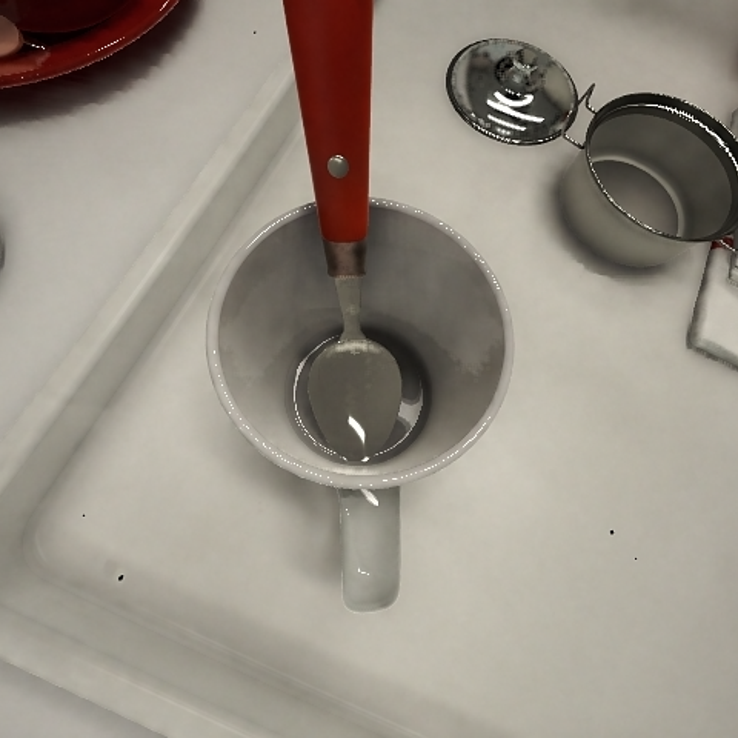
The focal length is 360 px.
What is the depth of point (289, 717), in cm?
13.6
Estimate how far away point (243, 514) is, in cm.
16.5
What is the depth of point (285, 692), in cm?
14.6
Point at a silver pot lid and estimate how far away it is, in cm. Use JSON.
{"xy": [512, 91], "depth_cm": 23.4}
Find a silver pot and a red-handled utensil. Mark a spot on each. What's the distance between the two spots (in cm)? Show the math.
Silver pot: at (666, 172), depth ≈ 23.8 cm
Red-handled utensil: at (351, 388), depth ≈ 16.1 cm
Offset across the image ≈ 24.7 cm
Depth offset = 23.8 − 16.1 = 7.7 cm
Distance = √(offset across the image² + depth offset²) = √(24.7² + 7.7²) = 25.9 cm
